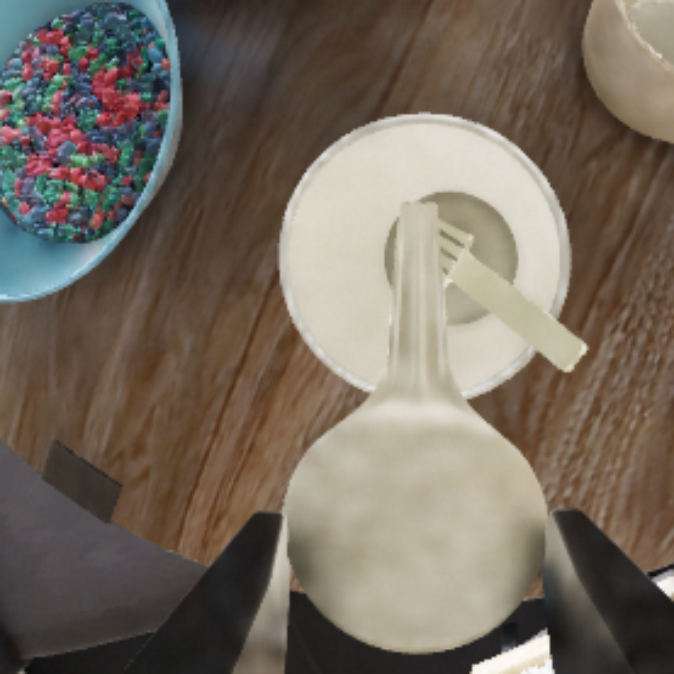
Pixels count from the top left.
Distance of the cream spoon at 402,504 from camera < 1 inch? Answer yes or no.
No.
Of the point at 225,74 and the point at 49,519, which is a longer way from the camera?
point at 49,519
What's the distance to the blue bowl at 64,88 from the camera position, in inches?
13.5
